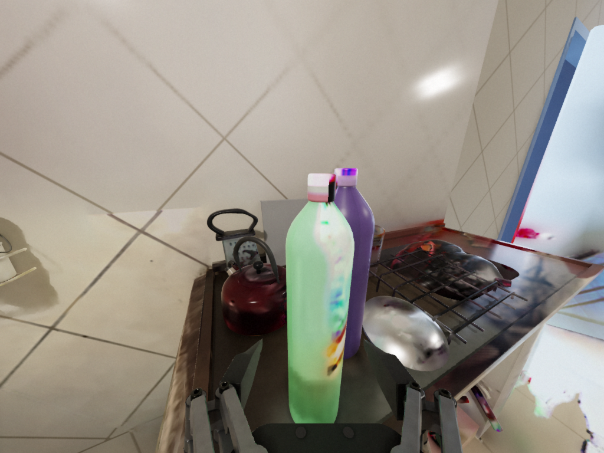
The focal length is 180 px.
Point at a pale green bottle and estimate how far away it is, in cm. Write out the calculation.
Position in the image: (318, 358)
Endpoints: (286, 298), (349, 298)
Size in pixels = 349 - 286 = 63 px
Physical size ≈ 6.6 cm
Distance = focal length × physical size / size in pixels = 180 × 6.6 / 63 = 18.9 cm
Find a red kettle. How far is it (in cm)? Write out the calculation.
Position in the image: (255, 307)
Endpoints: (252, 236), (254, 335)
Size in pixels = √((254 - 252)² + (335 - 236)²) = 99 px
Physical size ≈ 20.4 cm
Distance = focal length × physical size / size in pixels = 180 × 20.4 / 99 = 37.1 cm
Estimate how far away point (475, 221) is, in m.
1.278
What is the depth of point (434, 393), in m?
0.094
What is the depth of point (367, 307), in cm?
40.2
